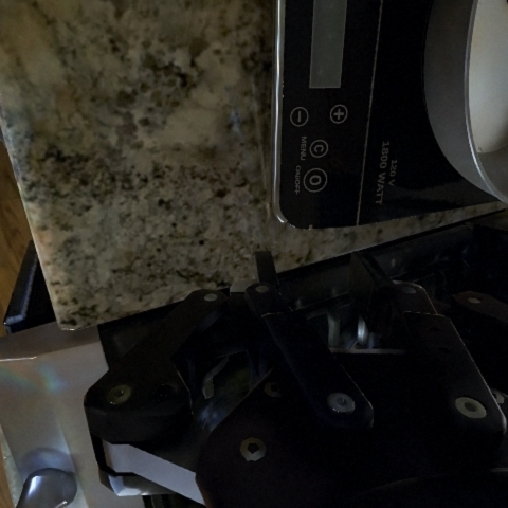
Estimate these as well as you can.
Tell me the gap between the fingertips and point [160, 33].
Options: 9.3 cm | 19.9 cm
19.9 cm
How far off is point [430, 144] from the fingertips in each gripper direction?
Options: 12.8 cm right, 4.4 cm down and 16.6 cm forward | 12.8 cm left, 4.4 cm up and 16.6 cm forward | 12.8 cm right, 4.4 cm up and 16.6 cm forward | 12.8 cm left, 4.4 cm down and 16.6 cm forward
12.8 cm right, 4.4 cm up and 16.6 cm forward
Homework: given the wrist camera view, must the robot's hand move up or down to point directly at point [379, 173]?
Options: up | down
up
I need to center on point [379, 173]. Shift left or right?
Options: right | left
right
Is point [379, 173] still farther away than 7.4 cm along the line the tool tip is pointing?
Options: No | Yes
Yes
